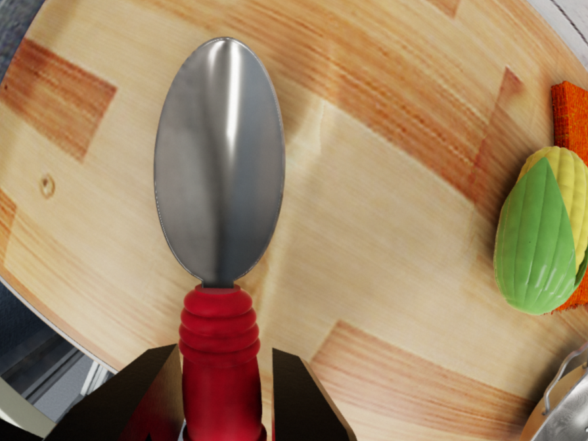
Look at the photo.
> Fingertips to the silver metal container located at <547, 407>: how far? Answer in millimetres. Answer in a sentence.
From the end effector fingertips to the silver metal container located at <547, 407> it is 155 millimetres.
